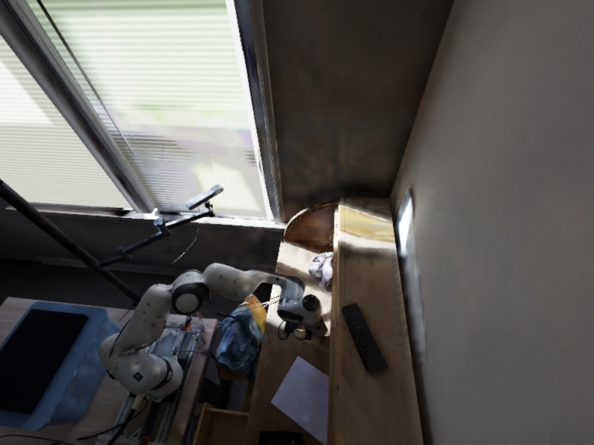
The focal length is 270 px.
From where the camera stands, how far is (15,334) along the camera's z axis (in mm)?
1139

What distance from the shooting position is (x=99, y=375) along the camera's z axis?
1.233 m

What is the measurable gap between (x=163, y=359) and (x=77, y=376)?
344 mm

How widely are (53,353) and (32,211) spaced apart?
619 millimetres

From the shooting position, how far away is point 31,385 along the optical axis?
1.018 m

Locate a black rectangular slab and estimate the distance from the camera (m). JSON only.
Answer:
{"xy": [56, 329], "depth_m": 1.148}

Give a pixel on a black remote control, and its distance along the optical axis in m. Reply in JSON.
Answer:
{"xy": [379, 363], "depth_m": 0.822}

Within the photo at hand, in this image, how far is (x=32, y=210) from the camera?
87.3 cm

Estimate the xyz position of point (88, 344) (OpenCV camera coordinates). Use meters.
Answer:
(-0.884, 0.517, 1.141)

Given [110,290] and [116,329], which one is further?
[110,290]

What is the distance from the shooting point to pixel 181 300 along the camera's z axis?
86.1 cm

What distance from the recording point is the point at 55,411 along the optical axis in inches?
39.53

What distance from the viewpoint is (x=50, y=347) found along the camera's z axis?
110.4cm

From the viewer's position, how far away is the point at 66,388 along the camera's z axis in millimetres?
1046

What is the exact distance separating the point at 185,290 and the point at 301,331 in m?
0.673

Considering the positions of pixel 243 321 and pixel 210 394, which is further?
pixel 210 394

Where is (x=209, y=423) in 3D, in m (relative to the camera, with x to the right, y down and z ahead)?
(-0.400, 0.918, 1.226)

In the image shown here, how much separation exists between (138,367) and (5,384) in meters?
0.609

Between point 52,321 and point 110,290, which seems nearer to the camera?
point 52,321
